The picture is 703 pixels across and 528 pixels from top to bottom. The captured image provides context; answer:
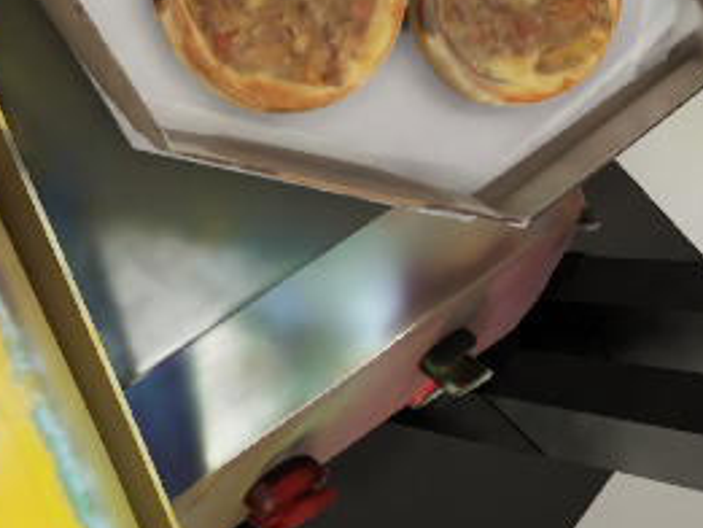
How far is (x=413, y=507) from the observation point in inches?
68.33

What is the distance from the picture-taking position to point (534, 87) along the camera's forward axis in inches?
30.93

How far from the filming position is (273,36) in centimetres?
73.9

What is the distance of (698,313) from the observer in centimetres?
121.4

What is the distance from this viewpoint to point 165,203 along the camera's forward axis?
73.8 centimetres

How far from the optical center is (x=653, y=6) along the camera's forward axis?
2.715 ft

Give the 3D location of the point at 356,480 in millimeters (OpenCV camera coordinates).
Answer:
(6, 204, 1711)

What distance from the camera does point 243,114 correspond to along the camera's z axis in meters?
0.747

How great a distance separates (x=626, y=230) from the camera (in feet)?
5.993

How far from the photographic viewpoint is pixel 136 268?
0.734 m
